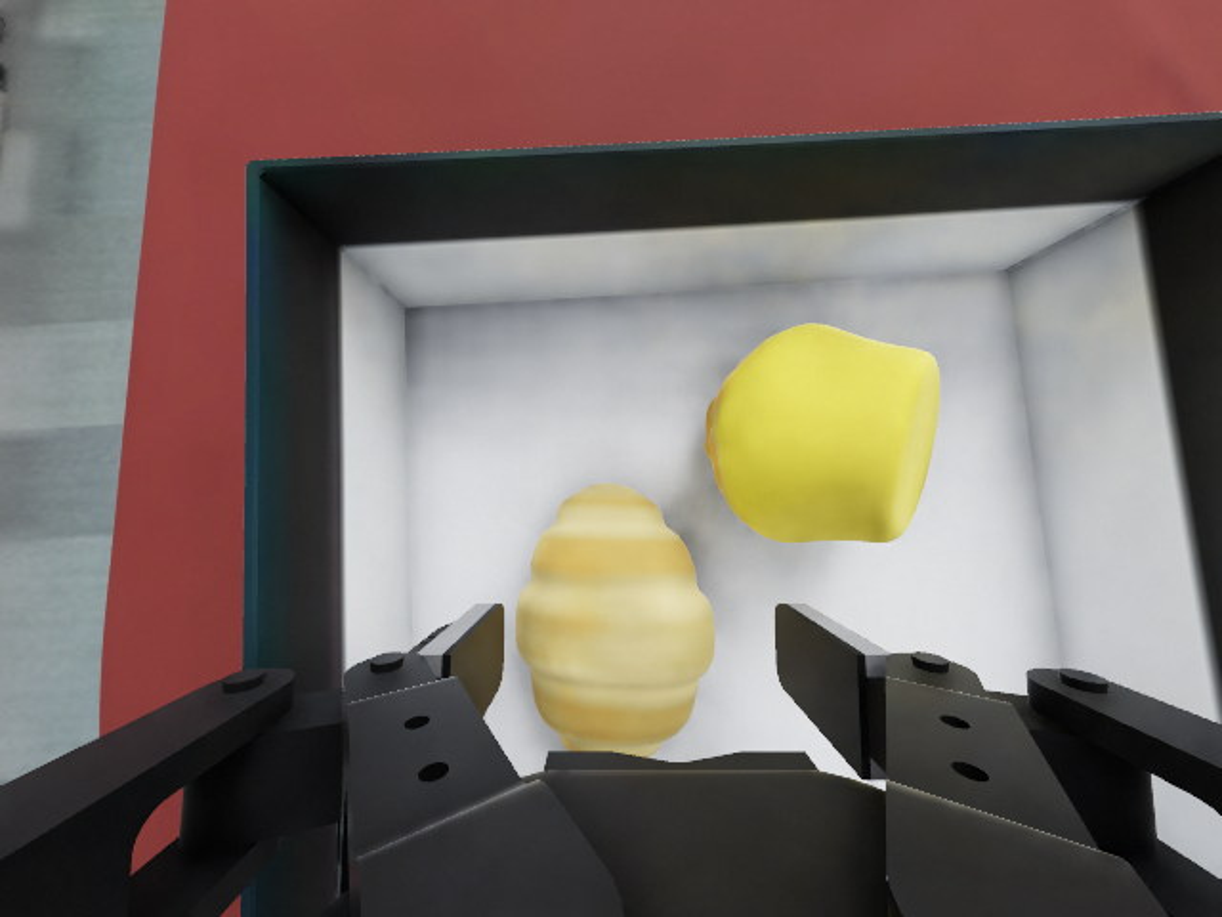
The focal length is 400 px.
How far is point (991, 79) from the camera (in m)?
0.17
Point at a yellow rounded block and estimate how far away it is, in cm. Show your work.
Location: (793, 465)
Edges: (797, 542), (840, 329)
Apparent size = sqrt((840 - 797)^2 + (542 - 329)^2) = 217 px
True size ≈ 6.0 cm
Distance from the camera = focal length * true size / apparent size = 400 * 6.0 / 217 = 11.1 cm
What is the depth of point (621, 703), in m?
0.11
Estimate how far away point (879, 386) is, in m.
0.09
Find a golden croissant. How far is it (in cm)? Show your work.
Location: (600, 682)
Edges: (515, 609), (714, 628)
Apparent size = sqrt((714 - 515)^2 + (628 - 609)^2) = 200 px
True size ≈ 6.1 cm
Distance from the camera = focal length * true size / apparent size = 400 * 6.1 / 200 = 12.2 cm
